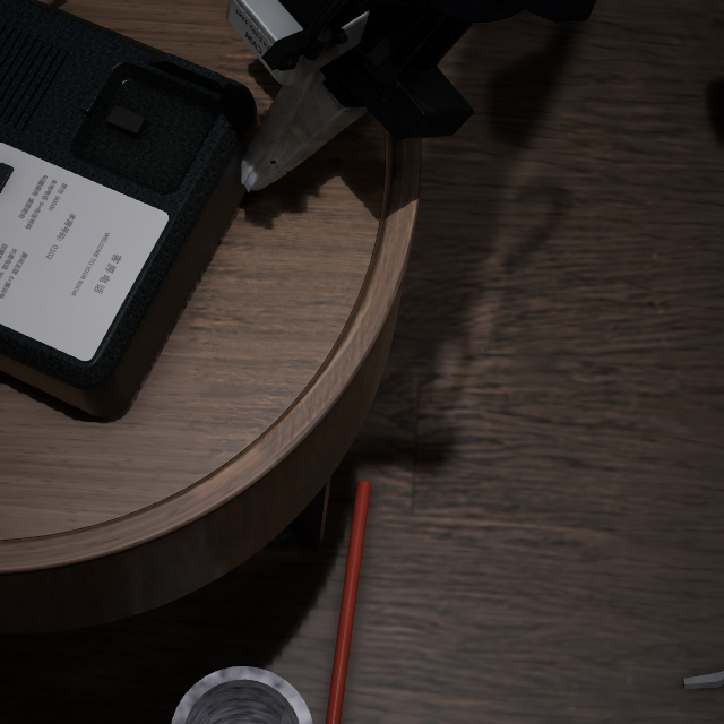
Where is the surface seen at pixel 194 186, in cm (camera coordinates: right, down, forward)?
(-7.3, -7.7, 88.3)

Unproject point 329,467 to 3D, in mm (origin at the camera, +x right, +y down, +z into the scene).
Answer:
(-16, 54, 1026)

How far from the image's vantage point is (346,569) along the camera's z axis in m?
1.46

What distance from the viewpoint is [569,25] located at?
1.60 m

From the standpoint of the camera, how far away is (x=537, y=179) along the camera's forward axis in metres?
1.56

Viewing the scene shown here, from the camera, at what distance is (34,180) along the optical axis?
34.98 inches

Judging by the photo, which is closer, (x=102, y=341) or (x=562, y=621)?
(x=102, y=341)

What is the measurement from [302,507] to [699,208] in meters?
0.63

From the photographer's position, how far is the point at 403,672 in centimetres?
144.3

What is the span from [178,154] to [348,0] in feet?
0.47

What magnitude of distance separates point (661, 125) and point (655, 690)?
441 mm

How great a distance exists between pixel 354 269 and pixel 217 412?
0.09 m

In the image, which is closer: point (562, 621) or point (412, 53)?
point (412, 53)

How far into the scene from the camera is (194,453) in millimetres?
907

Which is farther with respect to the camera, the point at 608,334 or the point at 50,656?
the point at 608,334

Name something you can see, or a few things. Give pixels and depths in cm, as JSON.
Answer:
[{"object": "grey strip", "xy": [700, 680], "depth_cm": 144.3}, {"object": "straw", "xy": [361, 508], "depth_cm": 146.6}]

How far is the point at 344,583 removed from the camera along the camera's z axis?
1.45 metres

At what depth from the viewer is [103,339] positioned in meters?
0.86
